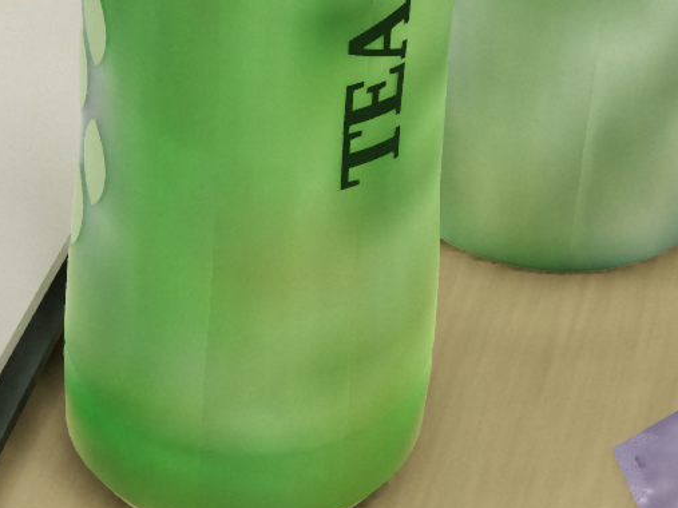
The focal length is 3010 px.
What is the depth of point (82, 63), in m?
0.493
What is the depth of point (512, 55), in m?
0.570
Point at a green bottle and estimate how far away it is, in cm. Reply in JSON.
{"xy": [305, 16], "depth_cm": 46.4}
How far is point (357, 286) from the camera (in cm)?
50.1
